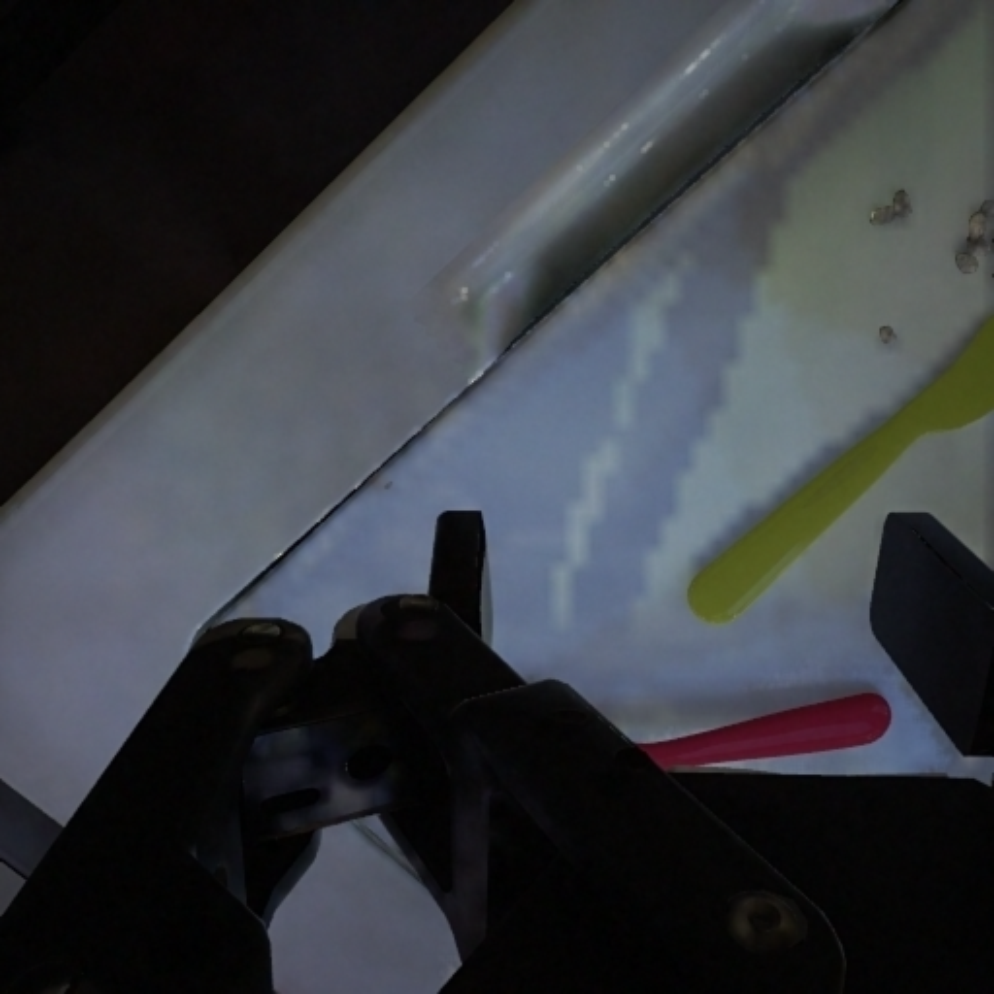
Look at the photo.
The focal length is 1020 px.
Prompt: Along the gripper's pointing direction, would the pink spoon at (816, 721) lie beyond a 0.1 m advance? (yes/no)
Response: Yes

Prompt: Where's the pink spoon relative to the claw, left or right? Reply in plain English.
Response: Going by the photo, right.

Prompt: Does the small grey-brown pellets at (975, 233) sit on the left-hand side of the gripper in this picture? (yes/no)
Response: No

